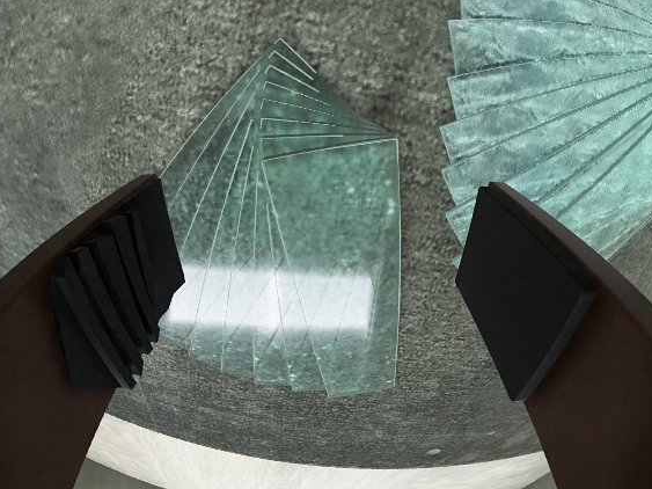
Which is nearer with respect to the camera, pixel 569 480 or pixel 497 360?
pixel 569 480

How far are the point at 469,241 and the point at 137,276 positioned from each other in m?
0.067

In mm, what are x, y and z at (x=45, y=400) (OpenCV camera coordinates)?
(-37, 21, 26)

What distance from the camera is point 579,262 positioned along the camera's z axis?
0.111 feet

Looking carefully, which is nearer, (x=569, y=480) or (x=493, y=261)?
(x=569, y=480)

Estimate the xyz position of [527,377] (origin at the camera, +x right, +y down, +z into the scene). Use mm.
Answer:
(32, 21, 39)

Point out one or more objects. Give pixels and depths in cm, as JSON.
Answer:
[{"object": "green glass fan", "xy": [244, 241], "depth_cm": 11.0}]

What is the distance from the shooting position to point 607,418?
0.024 m

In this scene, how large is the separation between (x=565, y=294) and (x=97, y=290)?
6.5 centimetres

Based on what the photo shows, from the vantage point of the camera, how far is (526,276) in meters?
0.043

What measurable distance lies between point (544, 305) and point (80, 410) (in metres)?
0.071

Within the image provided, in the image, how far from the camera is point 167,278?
0.062 metres

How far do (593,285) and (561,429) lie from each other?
2.2 cm

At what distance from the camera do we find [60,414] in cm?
2.8

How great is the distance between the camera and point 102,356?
0.038 meters

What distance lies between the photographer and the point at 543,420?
0.119 feet

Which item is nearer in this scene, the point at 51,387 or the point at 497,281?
the point at 51,387

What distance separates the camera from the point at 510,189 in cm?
5.6
